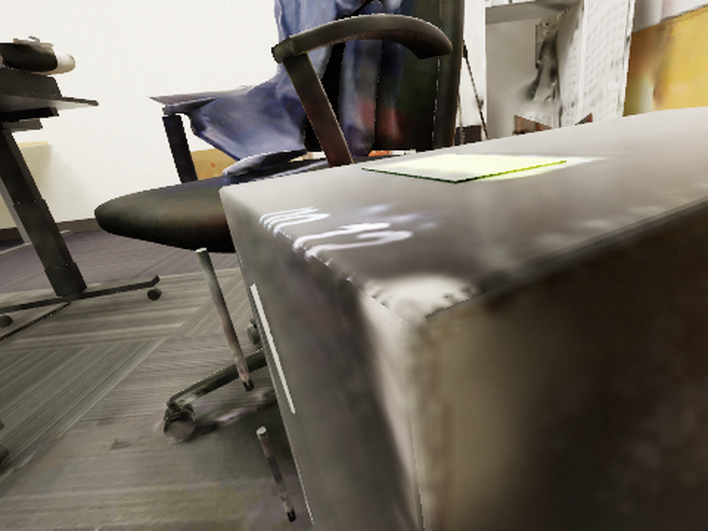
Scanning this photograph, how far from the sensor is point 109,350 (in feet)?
4.083

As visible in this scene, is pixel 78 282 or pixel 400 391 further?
pixel 78 282

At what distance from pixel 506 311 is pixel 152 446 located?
0.929m

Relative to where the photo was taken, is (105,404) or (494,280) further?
(105,404)

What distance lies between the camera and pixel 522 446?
7.3 centimetres

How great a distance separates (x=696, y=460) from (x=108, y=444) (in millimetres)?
996

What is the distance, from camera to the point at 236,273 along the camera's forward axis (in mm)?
1745

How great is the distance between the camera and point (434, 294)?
5.9 cm

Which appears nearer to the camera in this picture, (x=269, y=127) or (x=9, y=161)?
(x=269, y=127)

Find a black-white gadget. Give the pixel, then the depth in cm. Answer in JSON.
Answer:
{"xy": [31, 53], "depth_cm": 127.3}

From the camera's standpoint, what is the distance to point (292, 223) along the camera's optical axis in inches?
4.86

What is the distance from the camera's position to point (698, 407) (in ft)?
0.349

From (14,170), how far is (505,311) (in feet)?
5.841

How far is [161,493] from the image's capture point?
0.690m

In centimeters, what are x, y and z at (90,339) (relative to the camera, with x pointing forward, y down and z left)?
(134.0, 24.5, 85.6)

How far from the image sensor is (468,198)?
12.0 centimetres

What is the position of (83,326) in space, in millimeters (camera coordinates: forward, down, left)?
(1459, 219, 956)

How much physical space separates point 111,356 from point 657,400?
1388mm
